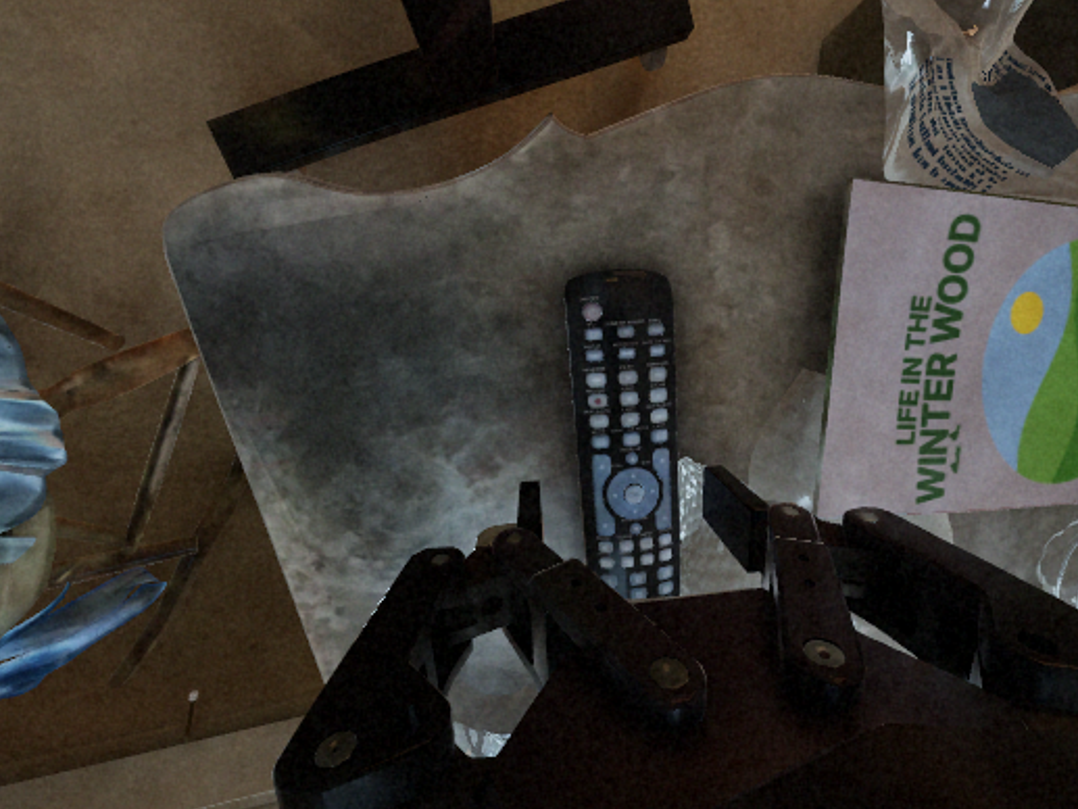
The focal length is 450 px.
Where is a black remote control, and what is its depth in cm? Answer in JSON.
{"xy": [630, 522], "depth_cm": 21.4}
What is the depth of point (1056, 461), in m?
0.240
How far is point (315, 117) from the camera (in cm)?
55.6
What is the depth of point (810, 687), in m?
0.068
